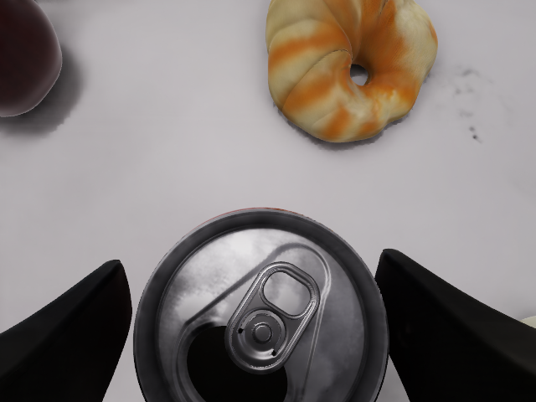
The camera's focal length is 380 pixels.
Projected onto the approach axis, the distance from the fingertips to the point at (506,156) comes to 12.7 cm.
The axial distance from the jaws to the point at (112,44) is 16.6 cm.
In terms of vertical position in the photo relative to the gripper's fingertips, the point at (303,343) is further down.
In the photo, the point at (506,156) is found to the right of the gripper.
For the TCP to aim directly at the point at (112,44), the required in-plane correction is 8.8 cm to the left and 6.9 cm up.
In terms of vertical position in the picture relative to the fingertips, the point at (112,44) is further up.
